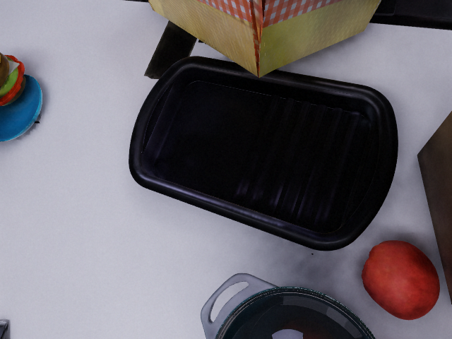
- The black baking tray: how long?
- Around 254 mm.
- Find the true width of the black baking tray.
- Around 151 mm.
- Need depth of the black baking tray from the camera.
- Around 337 mm.
